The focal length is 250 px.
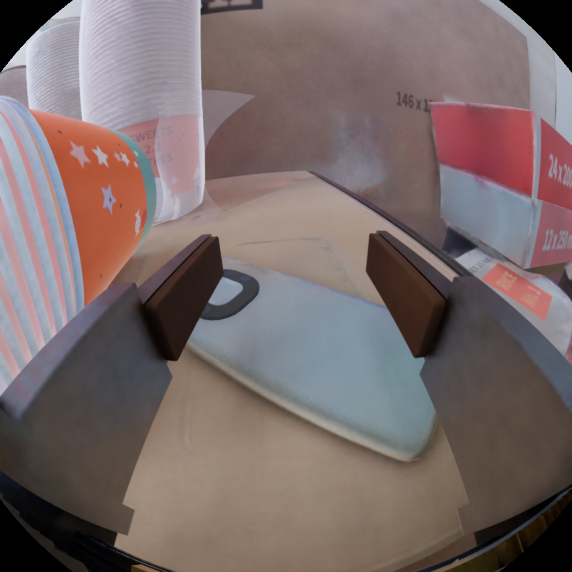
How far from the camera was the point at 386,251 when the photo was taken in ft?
0.22

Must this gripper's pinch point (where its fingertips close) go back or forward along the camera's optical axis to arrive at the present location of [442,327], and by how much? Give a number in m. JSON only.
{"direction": "back", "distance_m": 0.044}

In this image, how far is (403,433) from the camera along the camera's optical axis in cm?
6.9

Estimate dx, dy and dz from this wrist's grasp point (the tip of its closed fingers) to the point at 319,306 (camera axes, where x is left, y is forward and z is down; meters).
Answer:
(-0.015, 0.042, 0.022)

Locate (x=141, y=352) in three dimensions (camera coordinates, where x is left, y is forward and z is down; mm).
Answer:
(28, 41, 13)

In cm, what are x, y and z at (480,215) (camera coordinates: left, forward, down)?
(-46.6, 44.5, -17.0)

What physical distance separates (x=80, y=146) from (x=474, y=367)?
0.534 feet

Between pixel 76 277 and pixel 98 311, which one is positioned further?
pixel 76 277

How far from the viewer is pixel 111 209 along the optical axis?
0.11 meters

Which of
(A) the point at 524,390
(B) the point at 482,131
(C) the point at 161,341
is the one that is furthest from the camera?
(B) the point at 482,131

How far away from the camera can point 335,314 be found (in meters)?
0.12

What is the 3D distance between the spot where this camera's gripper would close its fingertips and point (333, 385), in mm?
52

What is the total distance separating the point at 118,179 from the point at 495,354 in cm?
17.3

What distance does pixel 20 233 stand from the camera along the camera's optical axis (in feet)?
0.14

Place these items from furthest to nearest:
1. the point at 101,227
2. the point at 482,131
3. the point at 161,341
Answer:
the point at 482,131
the point at 101,227
the point at 161,341

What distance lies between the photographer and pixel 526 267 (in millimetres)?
345

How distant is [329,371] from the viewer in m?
0.09

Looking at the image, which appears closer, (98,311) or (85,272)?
(98,311)

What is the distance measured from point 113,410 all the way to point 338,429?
72 millimetres

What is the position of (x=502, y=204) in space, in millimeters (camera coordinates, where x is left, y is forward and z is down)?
(-470, 366, -176)

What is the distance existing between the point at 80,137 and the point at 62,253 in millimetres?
71

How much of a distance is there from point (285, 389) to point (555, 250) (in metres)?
0.74

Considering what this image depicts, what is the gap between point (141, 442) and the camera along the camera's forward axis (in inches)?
1.36

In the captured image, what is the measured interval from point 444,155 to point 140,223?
696mm

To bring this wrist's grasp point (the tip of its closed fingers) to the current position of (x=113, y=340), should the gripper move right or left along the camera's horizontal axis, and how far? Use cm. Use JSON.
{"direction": "left", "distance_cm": 3.1}

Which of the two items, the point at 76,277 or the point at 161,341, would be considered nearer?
the point at 161,341

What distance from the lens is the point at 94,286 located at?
0.333 feet
